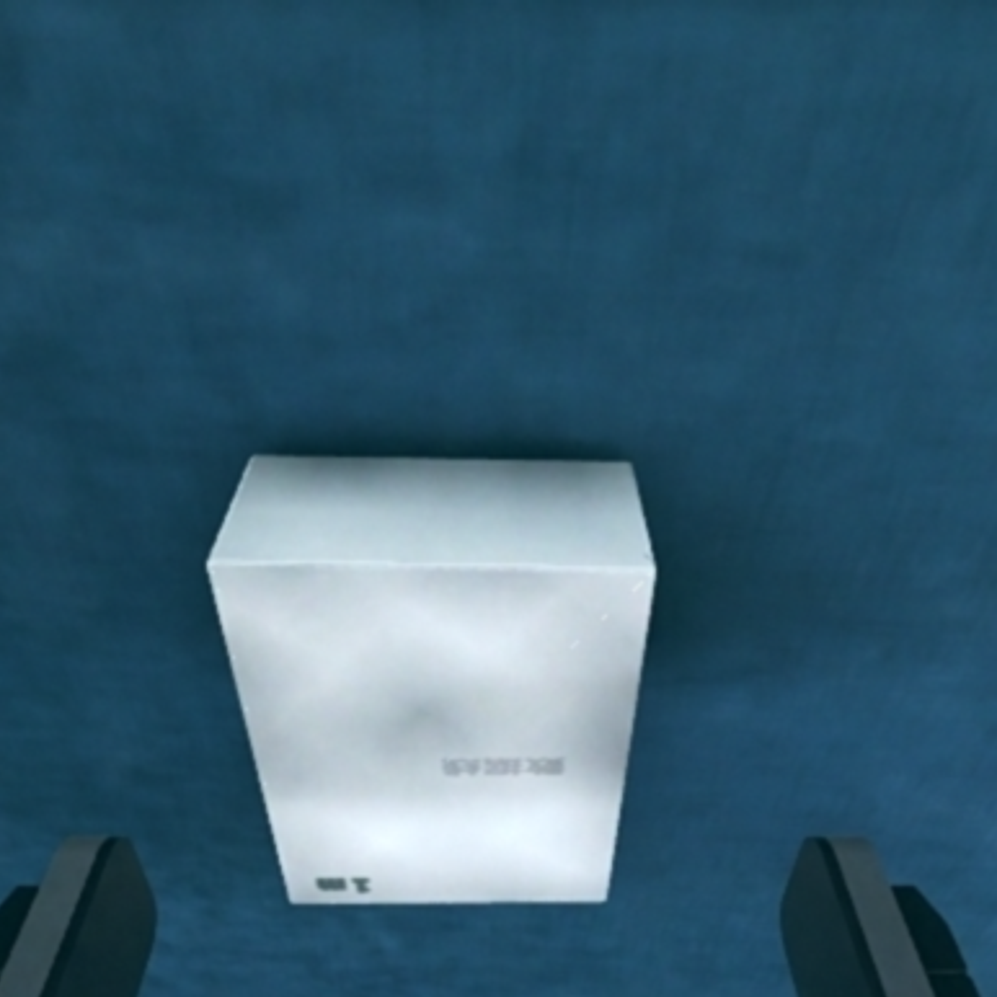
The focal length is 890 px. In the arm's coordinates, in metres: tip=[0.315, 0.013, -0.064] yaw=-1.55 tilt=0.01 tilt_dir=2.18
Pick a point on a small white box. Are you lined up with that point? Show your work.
Small white box: pixel (494, 703)
Spot straight below the gripper: (470, 769)
Error right in the picture: about 0.003 m
Error up in the picture: about 0.014 m
Picture right, in the arm's axes = (cos(yaw), sin(yaw)) = (cos(-1.55), sin(-1.55)) = (0.021, -1.000)
Picture up, in the arm's axes = (-sin(yaw), cos(yaw)) = (1.000, 0.021)
Move = error right * picture right + error up * picture up = 0.003 * (0.021, -1.000) + 0.014 * (1.000, 0.021) = (0.014, -0.003) m
Target = tip + move = (0.315, 0.013) + (0.014, -0.003) = (0.329, 0.010) m
Distance to move = sqrt(0.014^2 + (-0.003)^2) = 0.014 m
Lined up (within 0.02 m)? 0.014 < 0.02, so yes
